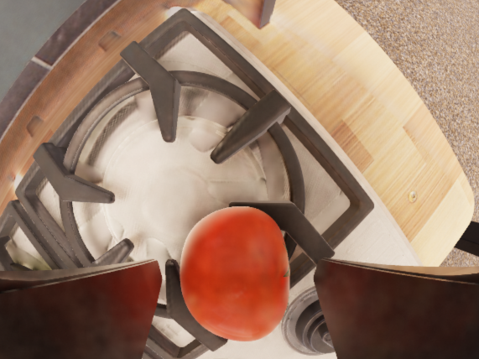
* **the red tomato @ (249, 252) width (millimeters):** 40
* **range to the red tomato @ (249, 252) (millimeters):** 82
